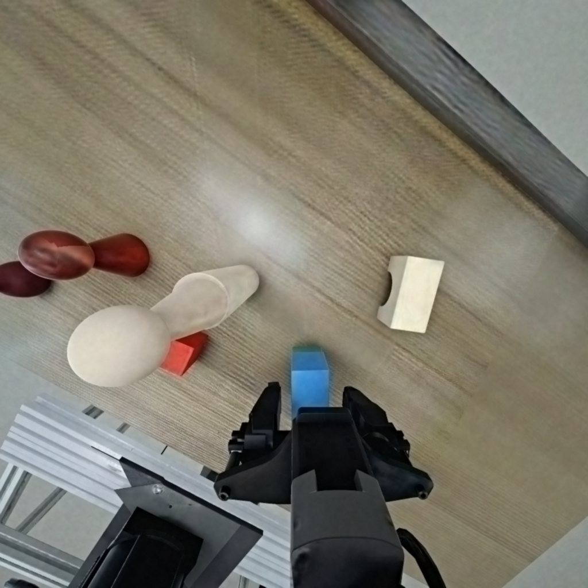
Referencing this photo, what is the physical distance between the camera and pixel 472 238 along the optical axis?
185 millimetres

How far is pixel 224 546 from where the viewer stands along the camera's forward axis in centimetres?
24.5

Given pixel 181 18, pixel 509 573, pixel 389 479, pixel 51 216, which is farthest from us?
pixel 509 573

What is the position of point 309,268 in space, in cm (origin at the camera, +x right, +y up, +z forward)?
(1.4, 2.4, 19.0)

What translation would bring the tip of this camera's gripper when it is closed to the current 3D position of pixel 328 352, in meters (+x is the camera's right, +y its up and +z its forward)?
(0.021, 0.021, 0.045)

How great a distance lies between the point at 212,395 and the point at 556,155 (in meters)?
0.378

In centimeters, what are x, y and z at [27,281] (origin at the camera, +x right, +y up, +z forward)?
(-22.5, 1.1, 17.4)

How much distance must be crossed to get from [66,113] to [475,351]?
1.375 ft

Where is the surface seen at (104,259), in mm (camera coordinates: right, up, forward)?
(-141, 25, 154)

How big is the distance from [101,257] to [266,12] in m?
0.220

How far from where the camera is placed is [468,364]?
8.17 inches

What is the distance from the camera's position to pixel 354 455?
0.075 metres

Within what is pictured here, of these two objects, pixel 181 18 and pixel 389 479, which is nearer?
pixel 389 479

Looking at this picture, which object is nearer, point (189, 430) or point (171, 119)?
point (171, 119)

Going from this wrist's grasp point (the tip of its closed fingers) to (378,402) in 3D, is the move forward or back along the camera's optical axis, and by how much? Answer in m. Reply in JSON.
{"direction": "forward", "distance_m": 0.055}

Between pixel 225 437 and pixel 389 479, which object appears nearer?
pixel 389 479

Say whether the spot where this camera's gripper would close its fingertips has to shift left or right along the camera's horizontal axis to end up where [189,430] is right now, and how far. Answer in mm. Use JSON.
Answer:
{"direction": "left", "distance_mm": 125}

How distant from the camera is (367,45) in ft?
0.537

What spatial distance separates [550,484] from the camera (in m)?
0.235

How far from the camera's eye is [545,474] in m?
0.232

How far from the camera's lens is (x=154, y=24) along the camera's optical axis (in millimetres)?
156

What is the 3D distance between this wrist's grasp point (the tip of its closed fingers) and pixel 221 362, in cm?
9.9

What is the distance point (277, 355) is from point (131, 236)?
0.170 meters

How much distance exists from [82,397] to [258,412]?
219 mm

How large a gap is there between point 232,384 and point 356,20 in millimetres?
324

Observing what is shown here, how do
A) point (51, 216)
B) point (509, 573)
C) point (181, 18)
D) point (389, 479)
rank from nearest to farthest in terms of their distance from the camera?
point (389, 479), point (181, 18), point (51, 216), point (509, 573)

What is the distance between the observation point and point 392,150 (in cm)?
17.2
